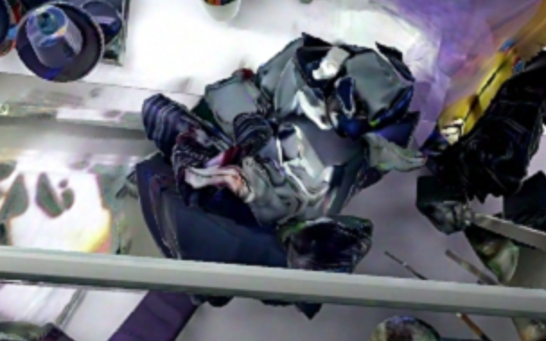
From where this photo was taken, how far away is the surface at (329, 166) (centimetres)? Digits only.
119
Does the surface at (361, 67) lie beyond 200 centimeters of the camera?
No.
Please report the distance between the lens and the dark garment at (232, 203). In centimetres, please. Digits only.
119
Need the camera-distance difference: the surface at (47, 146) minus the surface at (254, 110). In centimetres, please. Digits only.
32
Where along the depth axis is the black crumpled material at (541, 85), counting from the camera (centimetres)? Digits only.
124
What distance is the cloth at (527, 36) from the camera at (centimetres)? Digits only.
130
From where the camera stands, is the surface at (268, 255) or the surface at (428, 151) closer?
surface at (268, 255)
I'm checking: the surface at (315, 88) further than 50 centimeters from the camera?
Yes.
